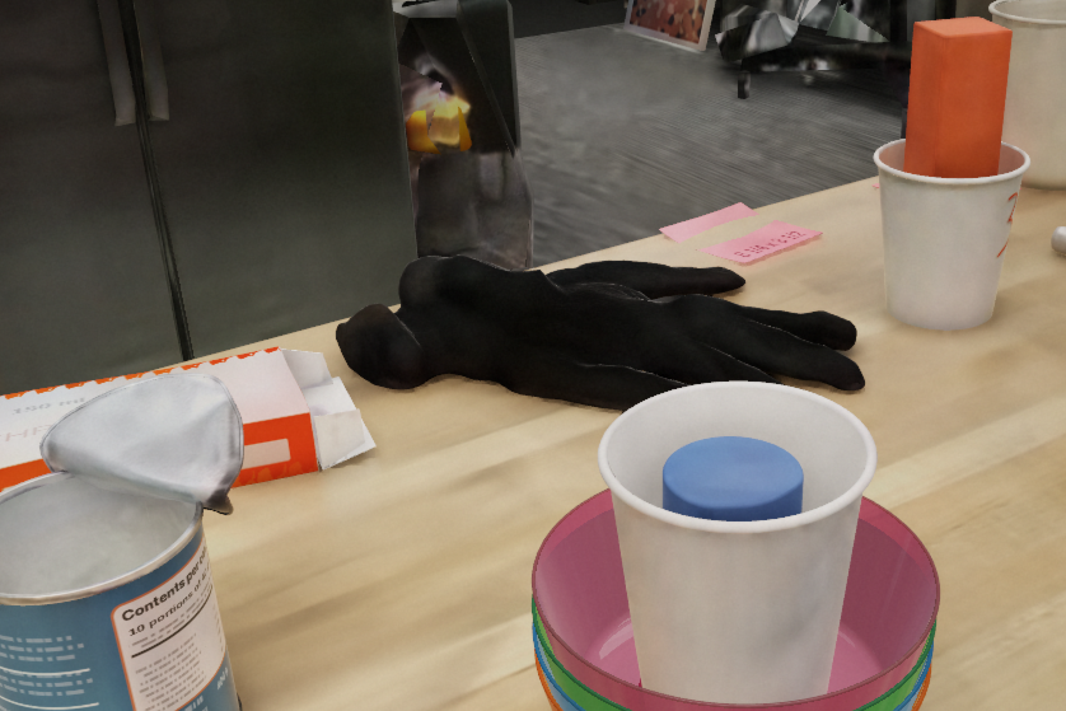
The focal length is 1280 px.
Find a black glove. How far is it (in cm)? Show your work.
Position in the image: (457, 305)
Endpoints: (337, 326), (854, 342)
Size in the image = √((854 − 337)² + (342 − 326)²) = 517 px
Physical size ≈ 27.1 cm
Distance = focal length × physical size ÷ size in the image = 1280 × 27.1 ÷ 517 = 67.1 cm
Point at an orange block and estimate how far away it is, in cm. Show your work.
Position in the image: (957, 118)
Endpoints: (908, 93), (1004, 100)
Size in the image = √((1004 − 908)² + (100 − 93)²) = 96 px
Physical size ≈ 5.0 cm
Distance = focal length × physical size ÷ size in the image = 1280 × 5.0 ÷ 96 = 66.7 cm
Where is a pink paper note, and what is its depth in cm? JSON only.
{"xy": [776, 233], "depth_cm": 83.5}
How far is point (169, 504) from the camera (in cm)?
43.0
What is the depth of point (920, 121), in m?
0.67
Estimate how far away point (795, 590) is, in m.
0.34
